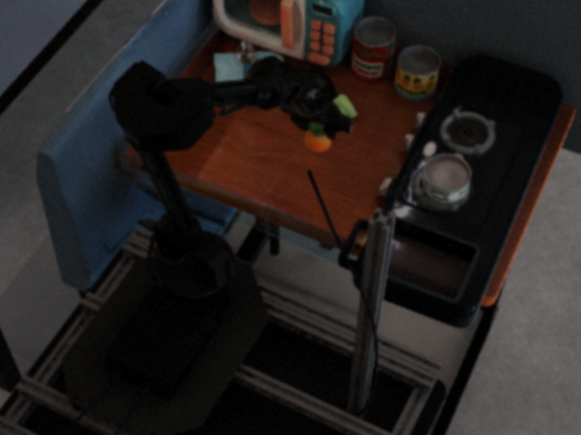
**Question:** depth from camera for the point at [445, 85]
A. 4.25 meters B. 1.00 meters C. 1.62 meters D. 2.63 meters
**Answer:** C

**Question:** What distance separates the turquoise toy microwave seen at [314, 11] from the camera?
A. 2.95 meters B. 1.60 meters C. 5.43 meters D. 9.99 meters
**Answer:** B

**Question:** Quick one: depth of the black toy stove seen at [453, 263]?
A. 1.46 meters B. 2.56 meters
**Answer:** A

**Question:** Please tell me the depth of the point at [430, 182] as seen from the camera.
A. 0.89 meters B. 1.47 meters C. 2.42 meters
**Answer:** B

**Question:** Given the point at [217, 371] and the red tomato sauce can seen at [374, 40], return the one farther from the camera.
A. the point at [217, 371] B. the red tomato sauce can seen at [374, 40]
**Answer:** B

